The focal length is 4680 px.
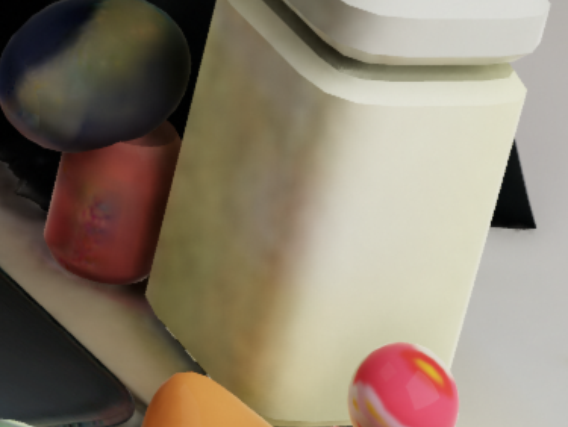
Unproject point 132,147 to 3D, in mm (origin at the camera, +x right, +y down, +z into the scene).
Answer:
(-26, -11, 816)

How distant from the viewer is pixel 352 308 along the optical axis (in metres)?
0.783

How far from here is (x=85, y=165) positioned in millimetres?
817

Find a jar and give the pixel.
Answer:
(365, 223)

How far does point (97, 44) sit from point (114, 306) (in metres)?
0.047

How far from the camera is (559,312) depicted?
0.859 meters

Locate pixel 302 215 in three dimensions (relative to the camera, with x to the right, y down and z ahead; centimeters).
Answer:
(0.3, 0.0, 77.4)

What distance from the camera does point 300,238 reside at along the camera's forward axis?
77.5 centimetres

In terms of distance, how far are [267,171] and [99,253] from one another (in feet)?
0.177

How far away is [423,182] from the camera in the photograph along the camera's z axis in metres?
0.777

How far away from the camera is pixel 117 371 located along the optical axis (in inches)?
31.47

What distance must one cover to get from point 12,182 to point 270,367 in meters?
0.090

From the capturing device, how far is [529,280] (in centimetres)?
86.8

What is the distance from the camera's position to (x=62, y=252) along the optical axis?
2.706 feet
